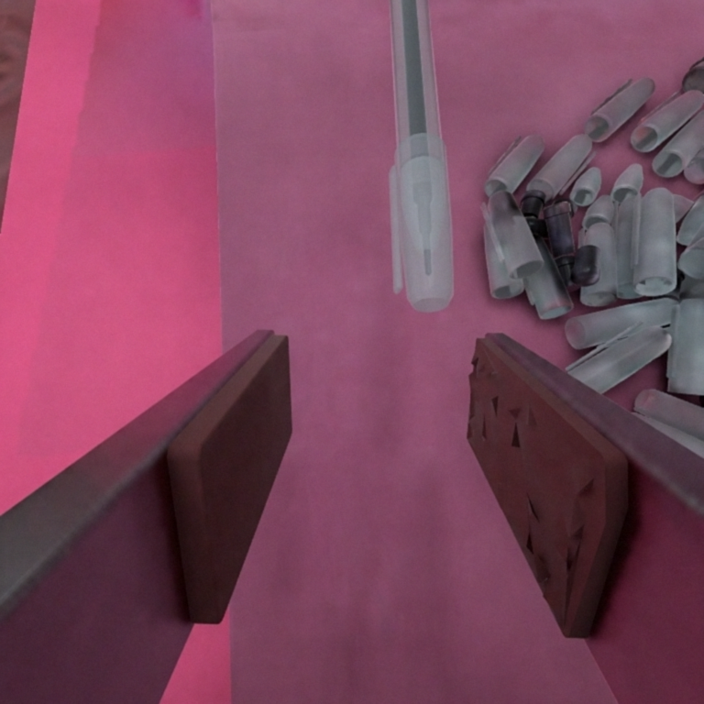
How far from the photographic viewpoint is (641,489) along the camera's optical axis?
0.107 ft

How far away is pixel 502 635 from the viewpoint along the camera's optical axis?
0.110 m

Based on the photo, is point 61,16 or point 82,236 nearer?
point 82,236

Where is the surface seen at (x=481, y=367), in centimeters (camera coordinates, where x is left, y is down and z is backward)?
(-2.3, 0.3, -6.9)

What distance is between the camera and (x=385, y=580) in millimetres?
115

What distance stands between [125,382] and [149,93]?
0.139 m

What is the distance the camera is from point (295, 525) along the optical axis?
0.121 m

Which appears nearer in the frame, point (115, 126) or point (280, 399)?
point (280, 399)

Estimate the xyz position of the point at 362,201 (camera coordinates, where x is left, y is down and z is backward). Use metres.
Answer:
(-0.004, -0.060, -0.157)

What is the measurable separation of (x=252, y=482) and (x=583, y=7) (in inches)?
10.08

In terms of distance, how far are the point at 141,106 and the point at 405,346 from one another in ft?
0.545

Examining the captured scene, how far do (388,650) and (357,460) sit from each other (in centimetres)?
5.2

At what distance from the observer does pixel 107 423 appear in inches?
5.36

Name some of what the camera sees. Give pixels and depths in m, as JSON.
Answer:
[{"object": "loose pen cap", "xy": [524, 152], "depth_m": 0.148}, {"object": "loose pen plug", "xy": [529, 197], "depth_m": 0.146}, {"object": "clear pen", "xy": [412, 27], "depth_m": 0.089}]

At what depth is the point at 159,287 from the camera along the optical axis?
15.2 cm

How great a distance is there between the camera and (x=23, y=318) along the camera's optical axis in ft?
0.491

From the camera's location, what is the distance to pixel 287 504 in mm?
123

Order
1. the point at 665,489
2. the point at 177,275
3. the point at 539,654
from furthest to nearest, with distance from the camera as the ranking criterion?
the point at 177,275
the point at 539,654
the point at 665,489
